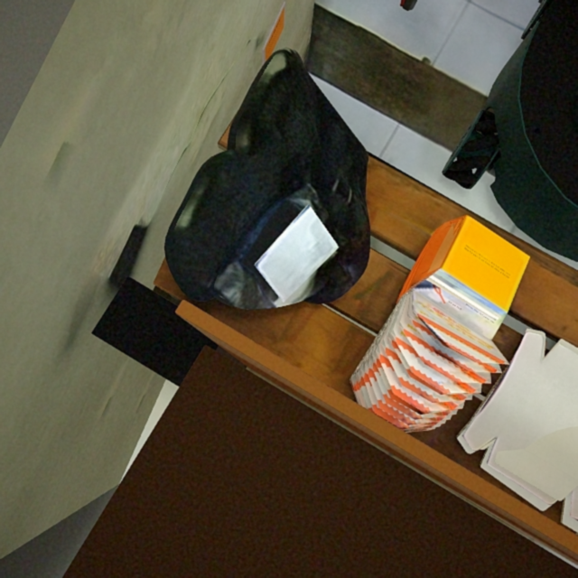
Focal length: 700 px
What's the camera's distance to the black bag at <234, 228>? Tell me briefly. Maybe 76.4 centimeters.
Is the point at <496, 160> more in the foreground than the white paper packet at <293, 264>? Nope
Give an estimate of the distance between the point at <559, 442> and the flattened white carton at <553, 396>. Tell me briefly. approx 5.7 centimeters
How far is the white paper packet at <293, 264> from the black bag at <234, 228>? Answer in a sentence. I'd say 7.7 centimeters.
